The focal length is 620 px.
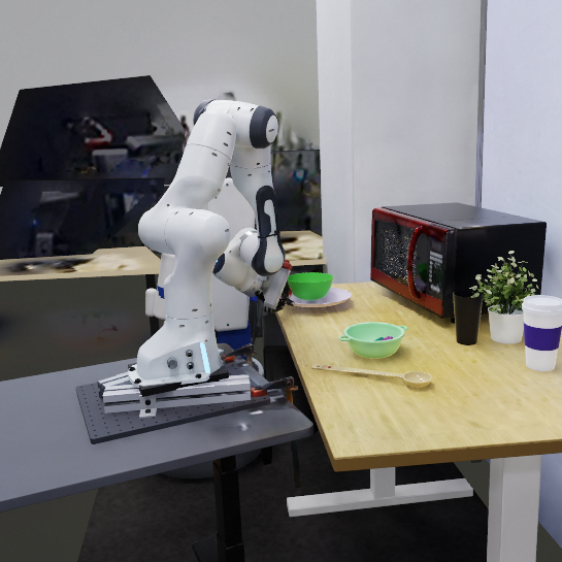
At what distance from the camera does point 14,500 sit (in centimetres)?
113.5

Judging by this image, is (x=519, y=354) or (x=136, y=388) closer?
(x=136, y=388)

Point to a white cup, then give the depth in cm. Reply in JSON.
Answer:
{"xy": [536, 339], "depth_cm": 145.8}

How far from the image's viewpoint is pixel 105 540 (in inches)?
87.17

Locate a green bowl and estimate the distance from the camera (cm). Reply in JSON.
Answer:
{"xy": [303, 288], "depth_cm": 203.7}

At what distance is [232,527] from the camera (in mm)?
1647

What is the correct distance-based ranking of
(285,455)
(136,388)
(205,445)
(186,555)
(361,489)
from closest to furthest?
(205,445), (136,388), (186,555), (361,489), (285,455)

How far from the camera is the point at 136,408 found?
1.42m

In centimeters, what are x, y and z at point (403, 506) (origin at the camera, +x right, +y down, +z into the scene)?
(45.3, 83.4, 233.1)

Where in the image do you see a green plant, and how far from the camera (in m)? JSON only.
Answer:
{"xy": [499, 315], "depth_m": 1.644}

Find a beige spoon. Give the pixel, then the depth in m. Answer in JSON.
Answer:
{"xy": [426, 377], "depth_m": 1.445}

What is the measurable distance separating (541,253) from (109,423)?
4.245ft

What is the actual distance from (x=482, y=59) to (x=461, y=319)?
1092mm

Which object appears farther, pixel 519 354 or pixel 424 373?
pixel 519 354

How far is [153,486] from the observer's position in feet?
8.31

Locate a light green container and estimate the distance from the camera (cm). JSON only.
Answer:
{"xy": [369, 332], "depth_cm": 170.4}

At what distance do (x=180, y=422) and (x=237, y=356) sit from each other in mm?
411

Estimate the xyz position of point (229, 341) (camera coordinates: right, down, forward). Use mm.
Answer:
(-212, 250, 2577)

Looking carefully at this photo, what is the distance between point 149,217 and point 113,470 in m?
0.56

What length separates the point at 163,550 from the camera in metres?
2.15

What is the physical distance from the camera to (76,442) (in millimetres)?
1320

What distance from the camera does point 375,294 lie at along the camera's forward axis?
7.158 feet

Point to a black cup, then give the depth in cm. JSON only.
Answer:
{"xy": [469, 318], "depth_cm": 163.9}
